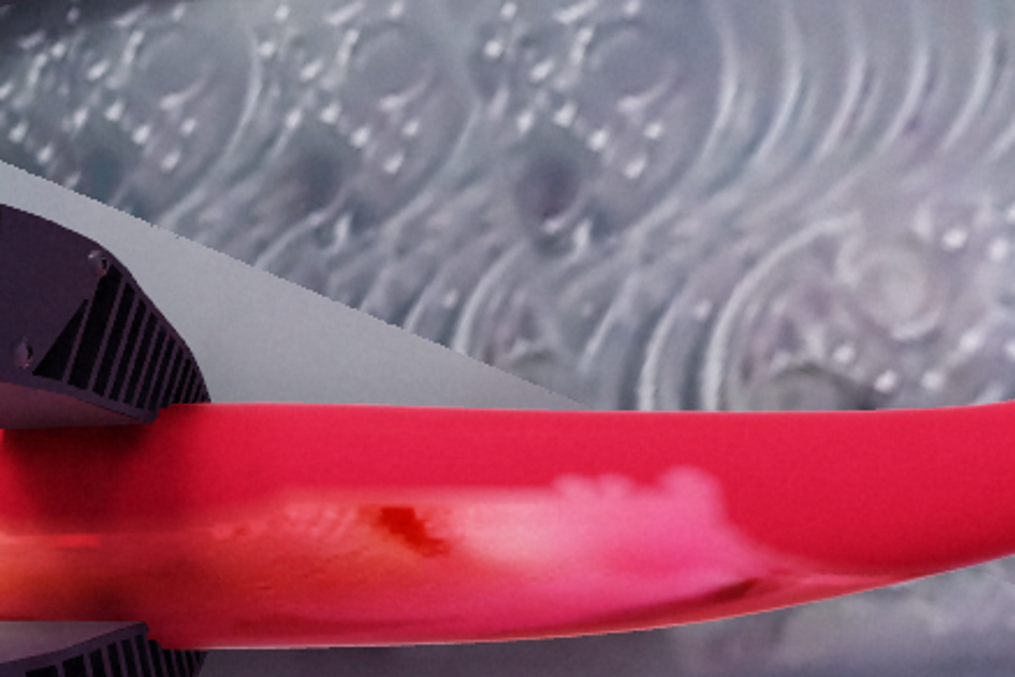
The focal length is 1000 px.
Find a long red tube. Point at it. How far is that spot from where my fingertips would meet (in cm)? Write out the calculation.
Where the fingertips would meet: at (152, 520), depth ~ 17.9 cm
Long red tube: at (156, 541), depth ~ 14.7 cm
Ahead = object depth - fingertip depth = 14.7 - 17.9 = -3.2 cm
Right of the fingertips ~ 1.4 cm
Down from the fingertips ~ -0.2 cm
Distance = sqrt(ahead**2 + right**2 + down**2) = sqrt((-3.2)**2 + 1.4**2 + (-0.2)**2) = 3.5 cm
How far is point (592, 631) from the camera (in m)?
0.145
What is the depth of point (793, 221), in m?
0.189
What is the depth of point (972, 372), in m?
0.180
